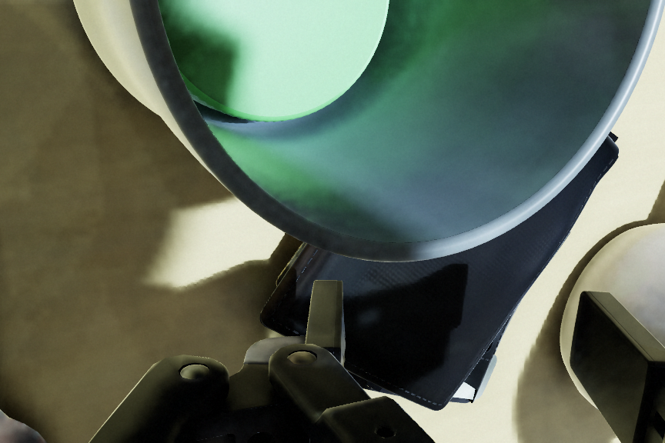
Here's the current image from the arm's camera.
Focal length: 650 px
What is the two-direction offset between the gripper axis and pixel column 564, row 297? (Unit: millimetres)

59 millimetres to the right, 33 millimetres down

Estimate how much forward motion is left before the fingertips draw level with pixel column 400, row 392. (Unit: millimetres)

roughly 29 millimetres

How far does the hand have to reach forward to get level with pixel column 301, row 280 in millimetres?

roughly 12 millimetres

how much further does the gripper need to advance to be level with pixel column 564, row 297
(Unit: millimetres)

roughly 83 millimetres

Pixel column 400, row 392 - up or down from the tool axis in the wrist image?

down

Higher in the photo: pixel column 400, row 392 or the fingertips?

the fingertips

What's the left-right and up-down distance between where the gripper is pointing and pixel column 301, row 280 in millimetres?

41 millimetres to the left, 4 millimetres up

